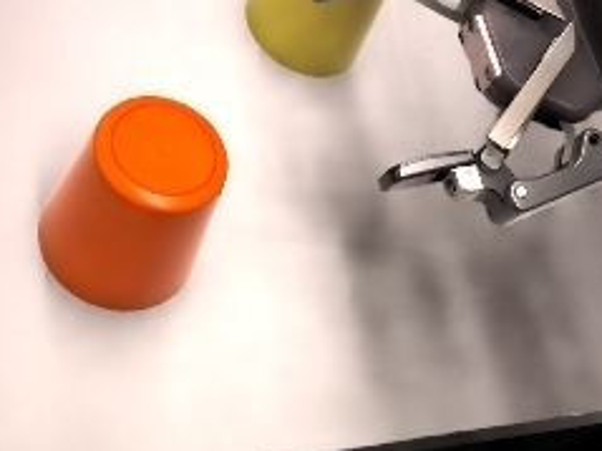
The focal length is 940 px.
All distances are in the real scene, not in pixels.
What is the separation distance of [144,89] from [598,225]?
30.0 centimetres

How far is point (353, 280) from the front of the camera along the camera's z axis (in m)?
0.510

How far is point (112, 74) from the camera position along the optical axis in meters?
0.513

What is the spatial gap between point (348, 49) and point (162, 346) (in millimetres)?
215

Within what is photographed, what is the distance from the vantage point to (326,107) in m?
0.561

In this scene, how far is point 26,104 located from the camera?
1.589 ft

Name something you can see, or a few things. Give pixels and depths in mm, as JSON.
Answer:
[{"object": "orange cup", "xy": [119, 225], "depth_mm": 398}]

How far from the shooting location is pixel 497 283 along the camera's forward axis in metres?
0.548

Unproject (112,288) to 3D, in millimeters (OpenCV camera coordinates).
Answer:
(-85, 29, 433)

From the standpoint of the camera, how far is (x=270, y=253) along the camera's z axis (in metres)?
0.498

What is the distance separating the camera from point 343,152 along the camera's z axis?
0.550 m

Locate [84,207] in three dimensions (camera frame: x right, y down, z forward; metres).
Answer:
(-0.091, -0.007, 0.405)

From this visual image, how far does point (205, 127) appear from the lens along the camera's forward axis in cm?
41.4
